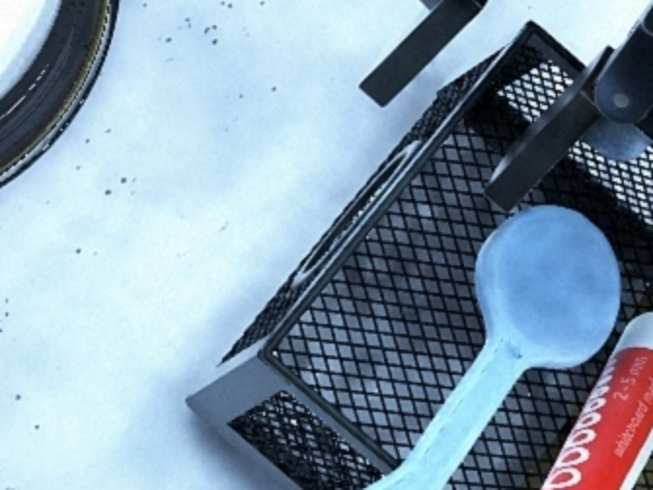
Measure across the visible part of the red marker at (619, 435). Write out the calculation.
Real size ≈ 1.7 cm
Endpoints: (581, 415), (650, 452)
Apparent size = √((650 − 581)² + (452 − 415)²) = 78 px
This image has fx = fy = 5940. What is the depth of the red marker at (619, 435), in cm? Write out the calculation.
Depth = focal length × real size / apparent size = 5940 × 1.7 / 78 = 129.5 cm
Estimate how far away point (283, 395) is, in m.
1.31
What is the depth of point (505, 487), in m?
1.32
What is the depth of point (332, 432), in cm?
125.4
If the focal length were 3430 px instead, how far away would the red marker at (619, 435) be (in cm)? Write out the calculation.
Depth = focal length × real size / apparent size = 3430 × 1.7 / 78 = 74.8 cm
